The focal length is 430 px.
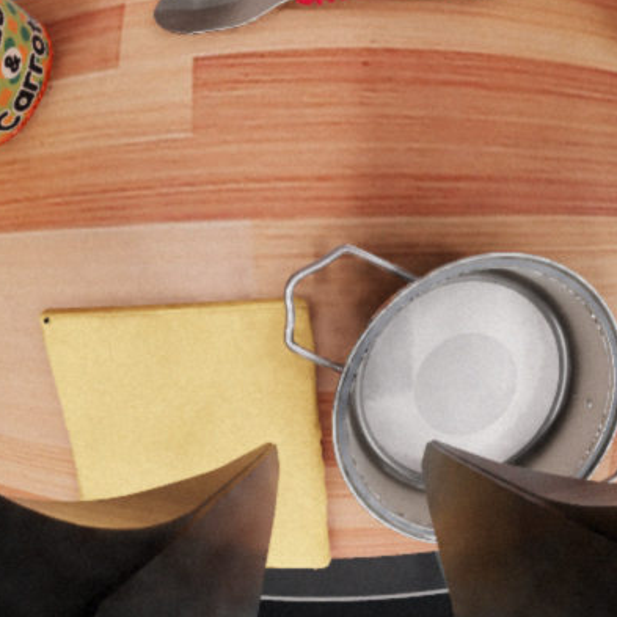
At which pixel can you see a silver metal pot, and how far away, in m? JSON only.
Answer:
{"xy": [490, 325], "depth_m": 0.149}

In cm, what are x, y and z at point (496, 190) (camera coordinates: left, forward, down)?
(-6.9, 14.4, -4.2)

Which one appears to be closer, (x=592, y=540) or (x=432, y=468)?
(x=592, y=540)

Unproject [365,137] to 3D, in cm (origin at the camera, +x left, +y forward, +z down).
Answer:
(-2.0, 14.4, -6.0)

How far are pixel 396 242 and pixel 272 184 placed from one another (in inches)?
1.91

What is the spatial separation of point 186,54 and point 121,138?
4.1 cm

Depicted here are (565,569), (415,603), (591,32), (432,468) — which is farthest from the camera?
(415,603)

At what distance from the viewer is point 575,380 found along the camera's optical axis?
147 millimetres

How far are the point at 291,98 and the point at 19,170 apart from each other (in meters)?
0.122

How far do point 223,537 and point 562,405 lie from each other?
146 millimetres

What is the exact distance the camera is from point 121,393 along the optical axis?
0.157 meters

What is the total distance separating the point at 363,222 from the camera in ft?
0.487

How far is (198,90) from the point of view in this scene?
14.4cm

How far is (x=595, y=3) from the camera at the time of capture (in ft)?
0.417

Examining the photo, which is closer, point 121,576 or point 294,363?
point 121,576

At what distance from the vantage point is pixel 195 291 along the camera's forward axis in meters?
0.155

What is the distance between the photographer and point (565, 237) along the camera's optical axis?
0.475 feet

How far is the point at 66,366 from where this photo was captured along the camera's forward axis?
6.19 inches
